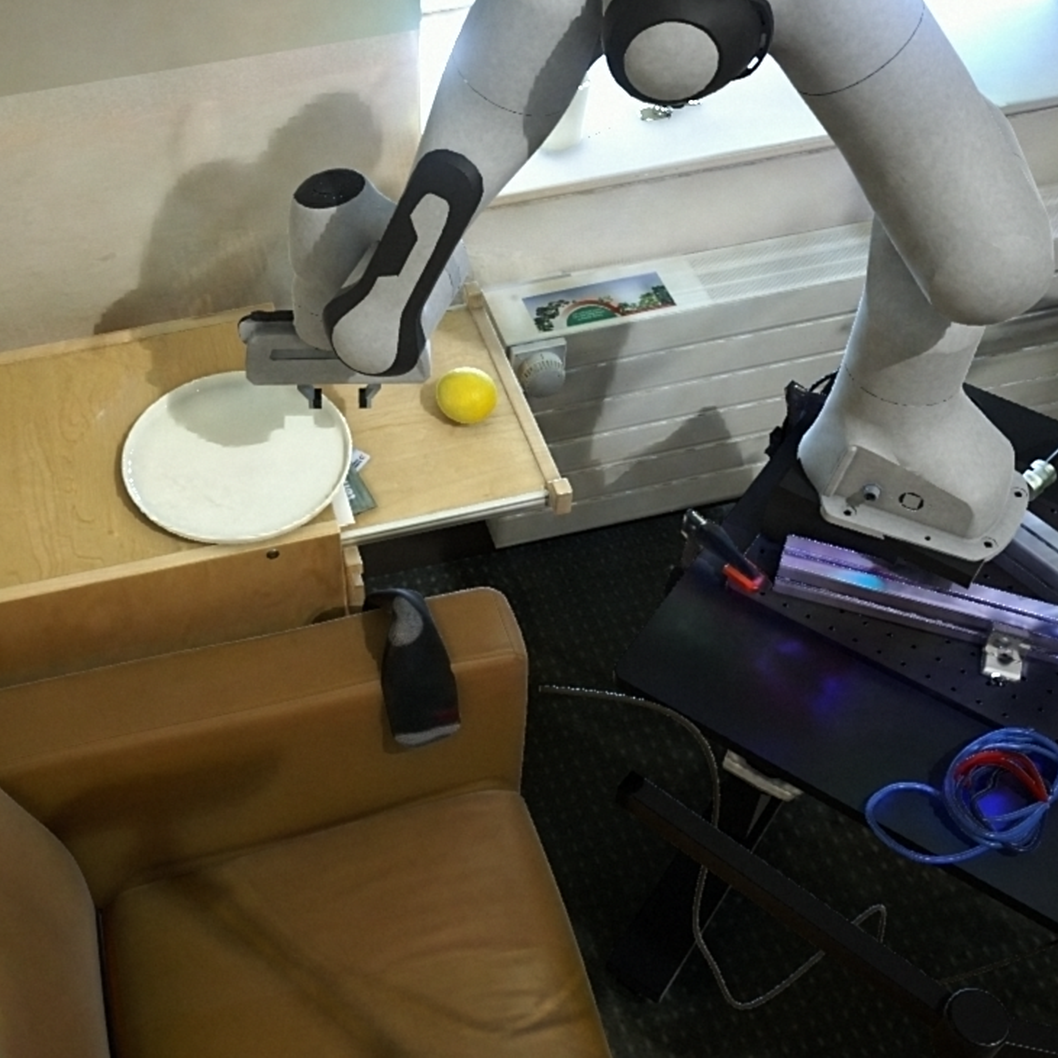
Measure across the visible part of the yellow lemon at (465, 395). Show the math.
Real size ≈ 7.3 cm
Opposite edges: (436, 395), (496, 395)
Apparent size = 496 - 436 = 60 px
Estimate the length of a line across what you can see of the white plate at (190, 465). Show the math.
Real size ≈ 26.4 cm
Opposite edges: (130, 431), (339, 489)
Apparent size = sqrt((339 - 130)^2 + (489 - 431)^2) = 217 px
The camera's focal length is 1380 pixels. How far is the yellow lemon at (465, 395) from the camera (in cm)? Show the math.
Distance = focal length * real size / apparent size = 1380 * 7.3 / 60 = 167.9 cm
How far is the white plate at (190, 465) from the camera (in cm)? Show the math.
Distance = focal length * real size / apparent size = 1380 * 26.4 / 217 = 167.9 cm
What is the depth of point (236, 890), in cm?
156.3
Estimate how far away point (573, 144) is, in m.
1.902
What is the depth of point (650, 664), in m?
1.397
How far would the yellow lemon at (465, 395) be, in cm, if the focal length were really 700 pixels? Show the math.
Distance = focal length * real size / apparent size = 700 * 7.3 / 60 = 85.2 cm
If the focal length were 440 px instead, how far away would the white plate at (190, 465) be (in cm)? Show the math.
Distance = focal length * real size / apparent size = 440 * 26.4 / 217 = 53.5 cm
